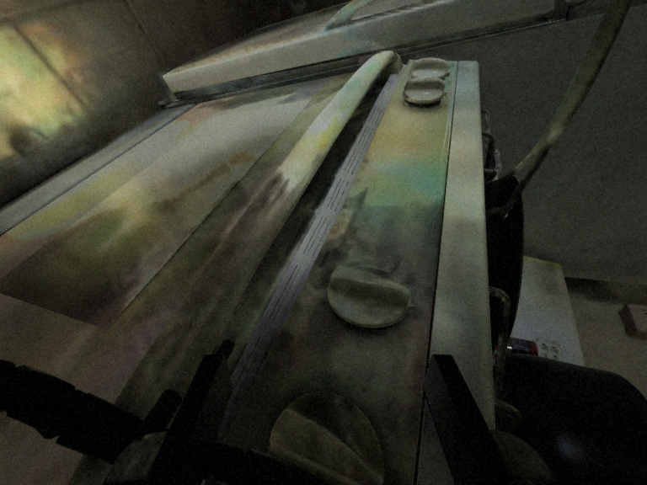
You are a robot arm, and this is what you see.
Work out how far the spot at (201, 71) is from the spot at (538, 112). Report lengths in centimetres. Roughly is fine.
83

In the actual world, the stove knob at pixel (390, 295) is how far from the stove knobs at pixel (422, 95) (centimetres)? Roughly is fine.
33

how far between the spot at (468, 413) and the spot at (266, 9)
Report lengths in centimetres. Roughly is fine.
177

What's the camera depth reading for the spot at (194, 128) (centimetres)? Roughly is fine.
60

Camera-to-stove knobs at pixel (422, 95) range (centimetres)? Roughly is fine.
38

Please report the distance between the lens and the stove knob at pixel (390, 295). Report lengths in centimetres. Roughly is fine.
17

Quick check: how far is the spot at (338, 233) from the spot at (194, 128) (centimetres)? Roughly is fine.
53

